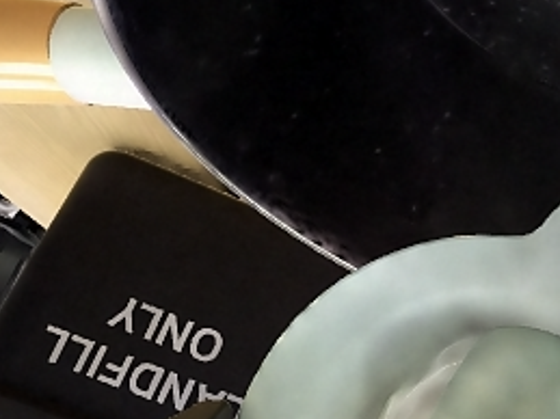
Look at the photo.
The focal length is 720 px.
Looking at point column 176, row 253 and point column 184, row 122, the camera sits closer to point column 184, row 122.
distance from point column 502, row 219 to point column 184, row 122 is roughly 9 cm
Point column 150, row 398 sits 39 cm from the camera.
